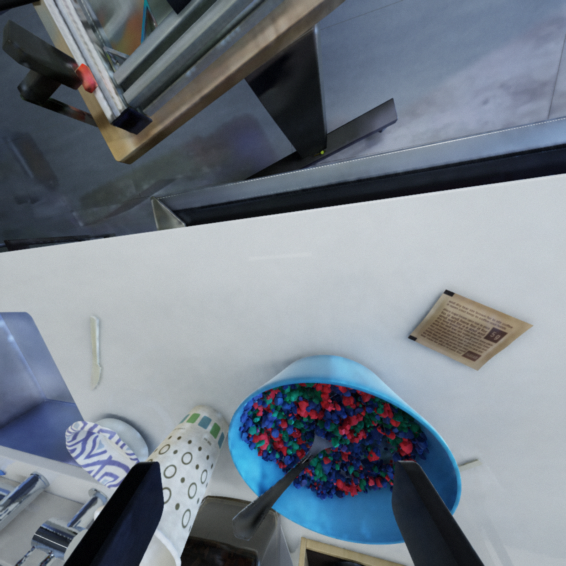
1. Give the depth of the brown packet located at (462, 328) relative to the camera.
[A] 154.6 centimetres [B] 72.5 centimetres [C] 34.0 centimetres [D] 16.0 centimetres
D
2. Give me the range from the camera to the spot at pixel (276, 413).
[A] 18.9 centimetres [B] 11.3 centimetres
A
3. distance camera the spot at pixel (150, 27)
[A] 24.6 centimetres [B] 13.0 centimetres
A
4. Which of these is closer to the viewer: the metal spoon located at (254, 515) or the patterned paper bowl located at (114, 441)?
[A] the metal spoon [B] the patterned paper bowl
A
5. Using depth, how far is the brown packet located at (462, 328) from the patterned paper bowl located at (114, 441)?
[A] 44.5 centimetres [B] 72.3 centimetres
A
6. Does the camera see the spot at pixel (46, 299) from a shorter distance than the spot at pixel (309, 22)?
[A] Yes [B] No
B
